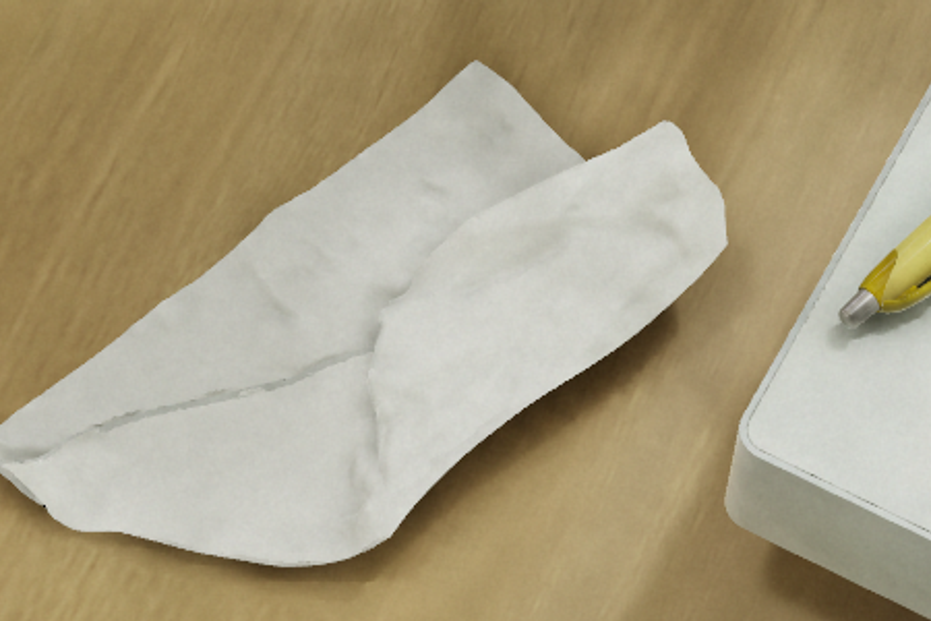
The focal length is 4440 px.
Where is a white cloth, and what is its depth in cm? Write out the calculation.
Position in the image: (404, 297)
Endpoints: (105, 531), (674, 126)
Apparent span = sqrt((674 - 105)**2 + (531 - 126)**2) = 698 px
Real span ~ 18.5 cm
Depth = focal length * real span / apparent span = 4440 * 18.5 / 698 = 117.7 cm
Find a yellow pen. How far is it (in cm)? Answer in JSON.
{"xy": [909, 270], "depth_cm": 110.1}
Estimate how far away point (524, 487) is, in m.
1.18
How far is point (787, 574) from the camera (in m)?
1.17
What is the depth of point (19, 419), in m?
1.19
